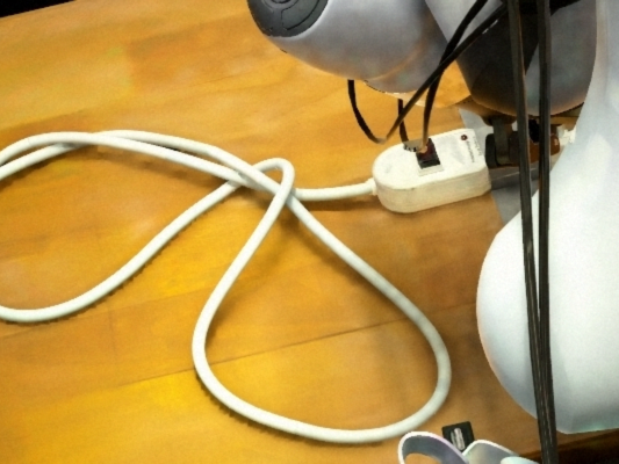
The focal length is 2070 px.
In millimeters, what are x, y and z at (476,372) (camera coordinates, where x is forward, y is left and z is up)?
(1402, -113, -95)

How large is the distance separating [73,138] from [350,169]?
0.220 m

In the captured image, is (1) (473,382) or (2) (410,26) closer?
(2) (410,26)

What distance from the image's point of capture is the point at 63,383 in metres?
1.457

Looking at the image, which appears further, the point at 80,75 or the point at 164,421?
the point at 80,75

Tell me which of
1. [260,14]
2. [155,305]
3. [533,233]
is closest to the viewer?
[533,233]

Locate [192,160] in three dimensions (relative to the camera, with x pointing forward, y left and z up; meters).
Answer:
(1.567, 0.089, 0.054)

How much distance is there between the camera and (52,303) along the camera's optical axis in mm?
1516

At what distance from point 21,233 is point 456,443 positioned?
0.437 metres

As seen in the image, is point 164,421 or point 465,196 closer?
point 164,421

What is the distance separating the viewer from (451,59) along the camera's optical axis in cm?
111.1

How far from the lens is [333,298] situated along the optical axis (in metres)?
1.474

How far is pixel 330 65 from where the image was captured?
3.886 feet

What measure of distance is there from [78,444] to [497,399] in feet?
0.941

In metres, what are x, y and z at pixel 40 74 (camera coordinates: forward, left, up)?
(1.709, 0.222, 0.130)

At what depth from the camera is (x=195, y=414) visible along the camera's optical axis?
1416 millimetres

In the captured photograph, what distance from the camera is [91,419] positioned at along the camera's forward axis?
1.428 meters

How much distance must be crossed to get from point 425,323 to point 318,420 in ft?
0.342

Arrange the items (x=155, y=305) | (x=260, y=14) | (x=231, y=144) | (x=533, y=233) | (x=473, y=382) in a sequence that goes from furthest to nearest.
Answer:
(x=231, y=144), (x=155, y=305), (x=473, y=382), (x=260, y=14), (x=533, y=233)

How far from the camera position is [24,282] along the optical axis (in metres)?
1.536

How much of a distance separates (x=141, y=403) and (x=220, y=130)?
27.9 cm

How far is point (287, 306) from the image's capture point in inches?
58.08

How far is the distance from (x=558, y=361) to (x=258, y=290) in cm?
63.9
